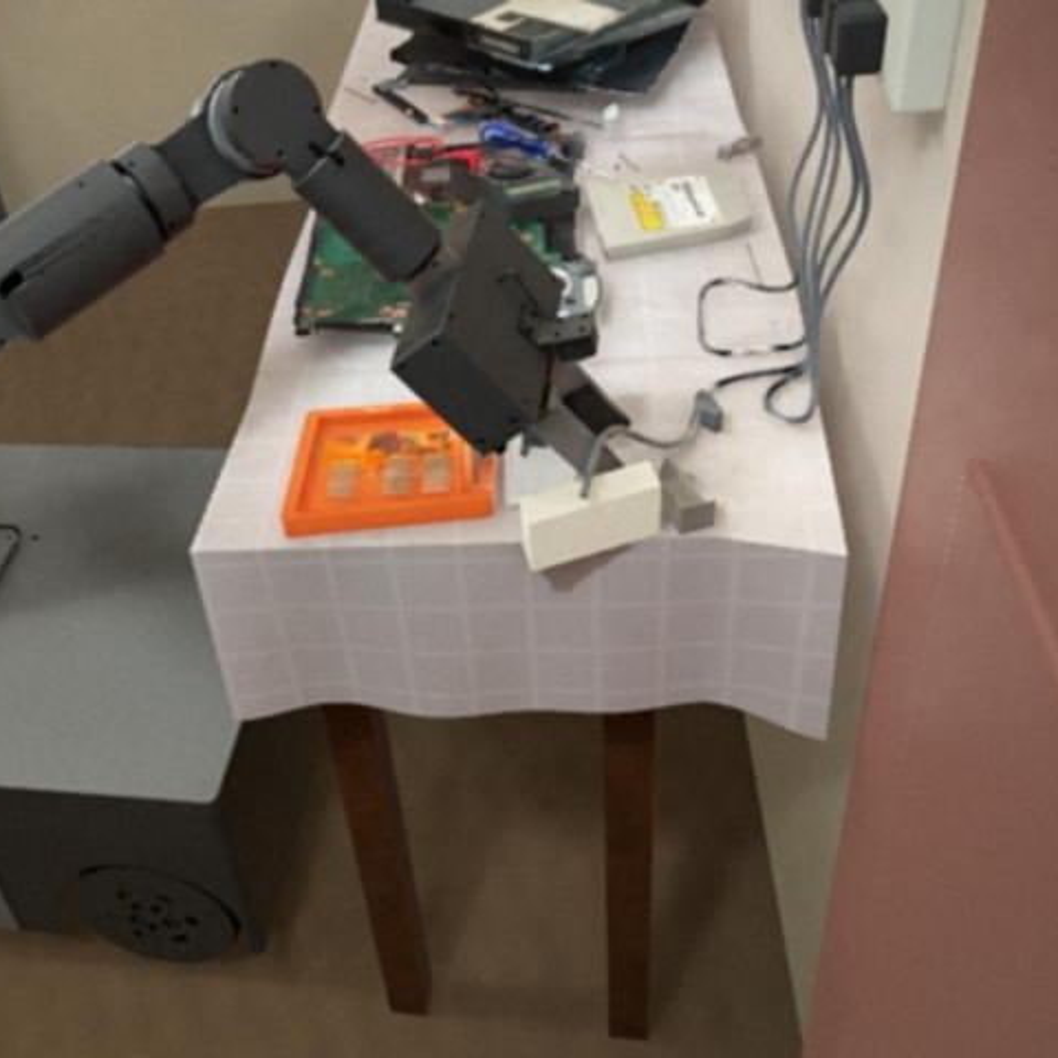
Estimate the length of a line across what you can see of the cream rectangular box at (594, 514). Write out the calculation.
Actual size ≈ 8.9 cm
Opposite edges: (522, 536), (661, 494)
Apparent size = √((661 - 522)² + (536 - 494)²) = 145 px
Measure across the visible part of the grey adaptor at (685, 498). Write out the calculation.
Actual size ≈ 5.1 cm
Opposite edges: (661, 465), (706, 528)
Apparent size = √((706 - 661)² + (528 - 465)²) = 77 px
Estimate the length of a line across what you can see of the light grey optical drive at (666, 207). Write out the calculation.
Actual size ≈ 12.9 cm
Opposite edges: (593, 221), (742, 193)
Apparent size = √((742 - 593)² + (221 - 193)²) = 152 px
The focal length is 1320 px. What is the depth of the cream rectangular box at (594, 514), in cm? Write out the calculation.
Distance = focal length · actual size / apparent size = 1320 · 8.9 / 145 = 81.0 cm
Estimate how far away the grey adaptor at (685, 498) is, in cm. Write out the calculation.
Distance = focal length · actual size / apparent size = 1320 · 5.1 / 77 = 87.4 cm
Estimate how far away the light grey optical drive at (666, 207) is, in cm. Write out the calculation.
Distance = focal length · actual size / apparent size = 1320 · 12.9 / 152 = 112.0 cm
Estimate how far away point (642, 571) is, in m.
0.859
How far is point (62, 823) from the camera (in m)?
1.319
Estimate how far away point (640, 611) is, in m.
0.884
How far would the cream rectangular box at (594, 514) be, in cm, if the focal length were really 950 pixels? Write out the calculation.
Distance = focal length · actual size / apparent size = 950 · 8.9 / 145 = 58.3 cm
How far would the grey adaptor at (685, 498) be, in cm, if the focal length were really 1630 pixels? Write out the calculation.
Distance = focal length · actual size / apparent size = 1630 · 5.1 / 77 = 108.0 cm
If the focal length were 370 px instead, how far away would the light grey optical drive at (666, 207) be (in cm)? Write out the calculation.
Distance = focal length · actual size / apparent size = 370 · 12.9 / 152 = 31.4 cm
